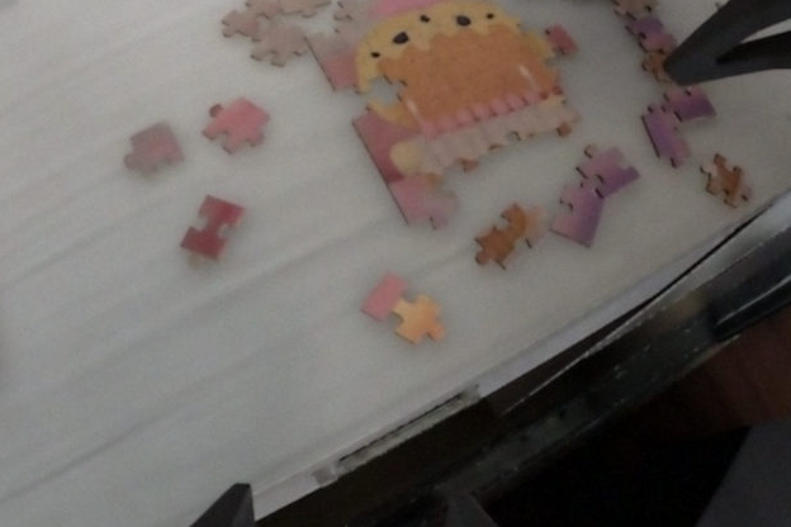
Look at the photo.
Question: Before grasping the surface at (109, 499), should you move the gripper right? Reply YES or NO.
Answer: NO

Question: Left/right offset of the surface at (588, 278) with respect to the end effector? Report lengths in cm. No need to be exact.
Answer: Right by 8 cm

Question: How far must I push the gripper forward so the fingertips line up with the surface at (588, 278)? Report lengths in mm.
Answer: About 104 mm

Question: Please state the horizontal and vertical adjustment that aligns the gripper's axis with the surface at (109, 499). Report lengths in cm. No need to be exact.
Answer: Left by 8 cm, down by 5 cm

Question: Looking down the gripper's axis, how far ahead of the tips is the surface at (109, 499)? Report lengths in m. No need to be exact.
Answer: About 0.05 m

